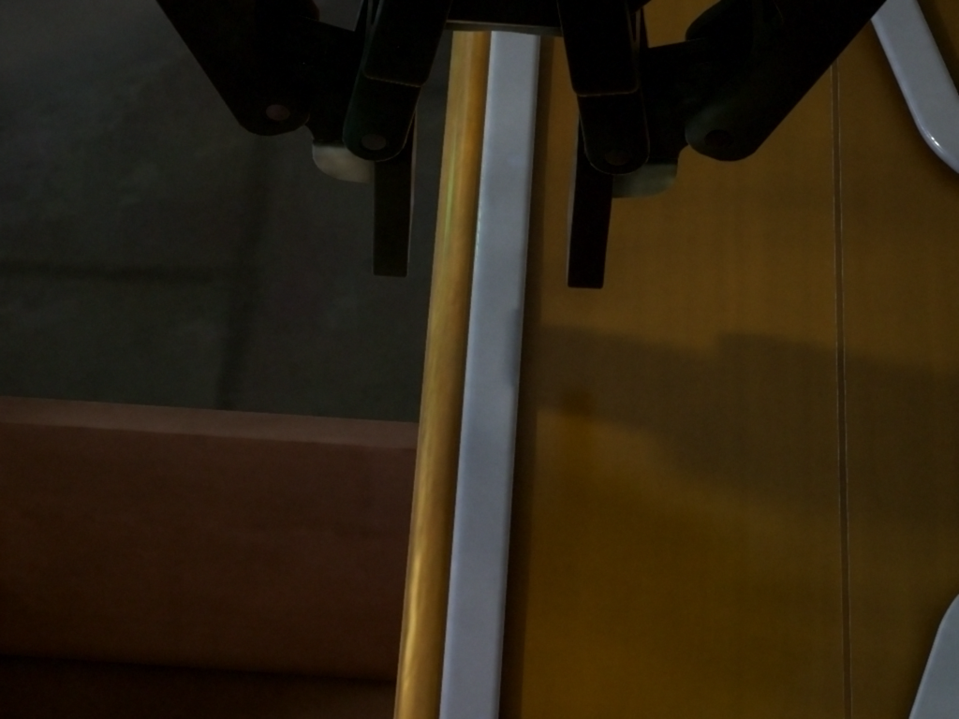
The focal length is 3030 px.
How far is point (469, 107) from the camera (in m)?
0.669
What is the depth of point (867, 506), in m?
0.602
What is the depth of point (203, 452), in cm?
101.8
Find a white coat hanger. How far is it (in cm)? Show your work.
Location: (482, 506)
Endpoints: (465, 374), (518, 378)
Apparent size = √((518 − 465)² + (378 − 374)²) = 53 px
Actual size ≈ 1.1 cm
Depth = focal length × actual size ÷ apparent size = 3030 × 1.1 ÷ 53 = 62.9 cm
